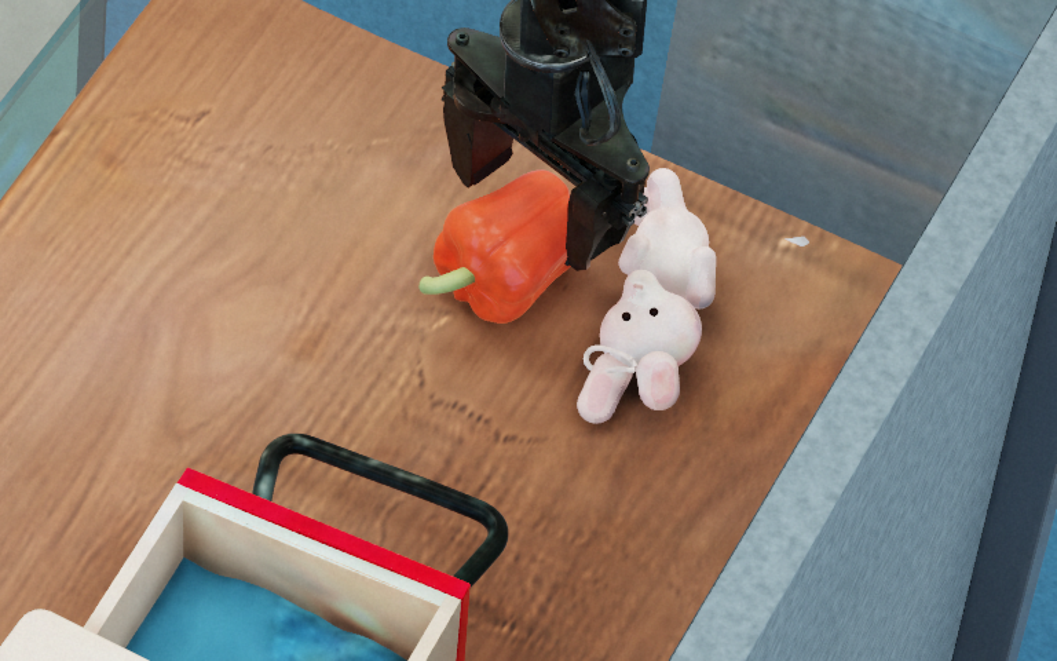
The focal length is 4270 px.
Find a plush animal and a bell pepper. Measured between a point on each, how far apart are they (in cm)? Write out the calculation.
Plush animal: pixel (642, 344), depth ≈ 168.2 cm
Bell pepper: pixel (501, 225), depth ≈ 168.4 cm
Offset in the image plane ≈ 7.3 cm
Depth offset = 168.4 - 168.2 = 0.2 cm
Straight-line distance = √(offset in the image plane² + depth offset²) = √(7.3² + 0.2²) = 7.3 cm
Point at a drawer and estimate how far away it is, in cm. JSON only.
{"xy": [196, 532], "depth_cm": 155.9}
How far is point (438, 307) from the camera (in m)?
1.717
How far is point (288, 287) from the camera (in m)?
1.719
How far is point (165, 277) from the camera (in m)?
1.719
